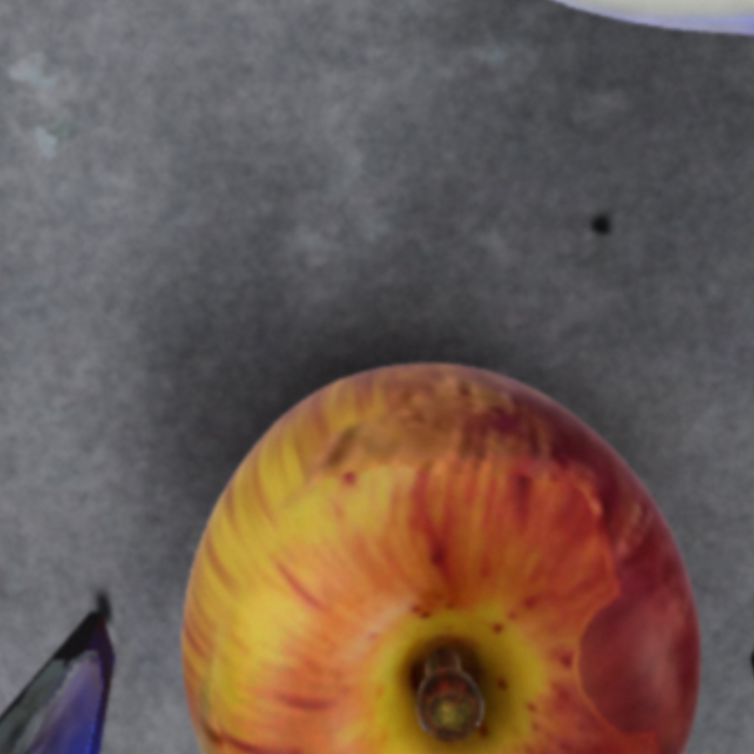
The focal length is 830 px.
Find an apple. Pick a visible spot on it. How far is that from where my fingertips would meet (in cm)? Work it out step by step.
Where the fingertips would meet: at (434, 643), depth ≈ 11.3 cm
Apple: at (534, 597), depth ≈ 9.6 cm
Forward = object depth − fingertip depth = 9.6 − 11.3 = -1.7 cm
Right of the fingertips ≈ 1.0 cm
Down from the fingertips ≈ -1.1 cm
Distance = √(forward² + right² + down²) = √((-1.7)² + 1.0² + (-1.1)²) = 2.3 cm
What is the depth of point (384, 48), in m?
0.148
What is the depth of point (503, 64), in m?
0.149
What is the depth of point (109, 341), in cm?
15.6
